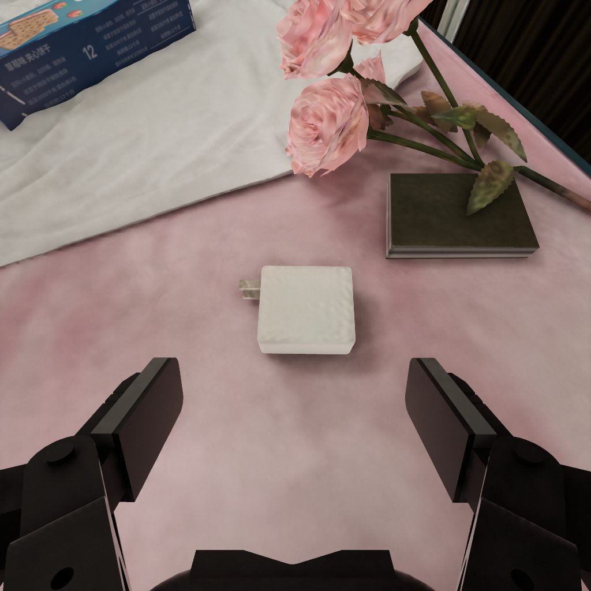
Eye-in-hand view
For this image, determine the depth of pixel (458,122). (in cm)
18.1

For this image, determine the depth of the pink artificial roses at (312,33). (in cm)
17.0

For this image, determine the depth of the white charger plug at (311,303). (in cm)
16.9

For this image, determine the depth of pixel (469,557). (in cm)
4.2

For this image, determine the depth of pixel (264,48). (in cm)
31.5

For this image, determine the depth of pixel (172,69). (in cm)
30.1

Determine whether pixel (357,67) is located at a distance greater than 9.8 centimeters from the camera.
Yes.

